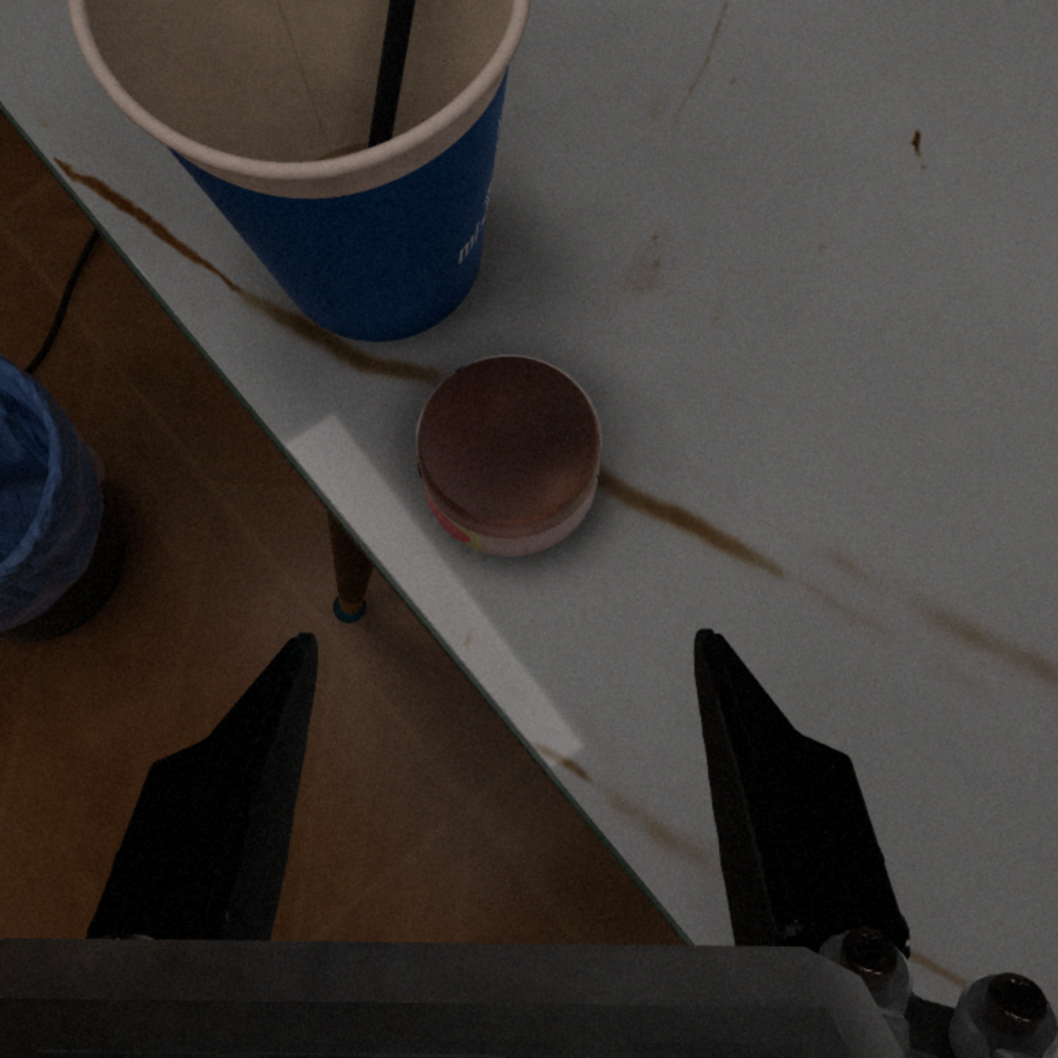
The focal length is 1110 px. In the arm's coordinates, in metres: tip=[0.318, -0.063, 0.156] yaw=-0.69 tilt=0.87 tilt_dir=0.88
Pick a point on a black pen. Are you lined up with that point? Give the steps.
Black pen: at (398, 47)
Spot straight below the gripper: (512, 722)
Gap right in the picture ≈ -0.026 m
Gap up in the picture ≈ 0.147 m
Picture right, in the arm's axes = (cos(yaw), sin(yaw)) = (cos(-0.69), sin(-0.69)) = (0.771, -0.637)
Picture up, in the arm's axes = (-sin(yaw), cos(yaw)) = (0.637, 0.771)
Move = gap right · picture right + gap up · picture up = -0.026 · (0.771, -0.637) + 0.147 · (0.637, 0.771) = (0.074, 0.130) m
Goal = tip + move = (0.318, -0.063) + (0.074, 0.130) = (0.392, 0.067) m
Distance to move = √(0.074² + 0.130²) = 0.150 m
Lined up (within 0.02 m)? 0.150 ≥ 0.02, so no
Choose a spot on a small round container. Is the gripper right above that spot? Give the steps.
Small round container: at (481, 437)
Spot straight below the gripper: (512, 722)
Gap right in the picture ≈ -0.007 m
Gap up in the picture ≈ 0.064 m
Picture right, in the arm's axes = (cos(yaw), sin(yaw)) = (cos(-0.69), sin(-0.69)) = (0.771, -0.637)
Picture up, in the arm's axes = (-sin(yaw), cos(yaw)) = (0.637, 0.771)
Move = gap right · picture right + gap up · picture up = -0.007 · (0.771, -0.637) + 0.064 · (0.637, 0.771) = (0.035, 0.054) m
Goal = tip + move = (0.318, -0.063) + (0.035, 0.054) = (0.353, -0.009) m
Distance to move = √(0.035² + 0.054²) = 0.064 m
Lined up (within 0.02 m)? 0.064 ≥ 0.02, so no
